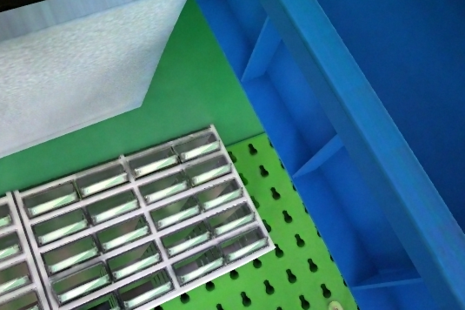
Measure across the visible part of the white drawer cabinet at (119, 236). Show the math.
Actual span ≈ 33.1 cm
Edge pixels: (35, 265), (248, 194)
Span in pixels = sqrt((248 - 35)^2 + (265 - 194)^2) = 225 px
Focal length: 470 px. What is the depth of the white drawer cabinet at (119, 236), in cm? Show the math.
Distance from the camera = focal length * actual span / span in pixels = 470 * 33.1 / 225 = 69.1 cm
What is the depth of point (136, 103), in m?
0.529
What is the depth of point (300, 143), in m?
0.315
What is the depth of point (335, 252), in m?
0.290
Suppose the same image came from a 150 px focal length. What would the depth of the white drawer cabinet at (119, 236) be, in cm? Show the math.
Distance from the camera = focal length * actual span / span in pixels = 150 * 33.1 / 225 = 22.1 cm
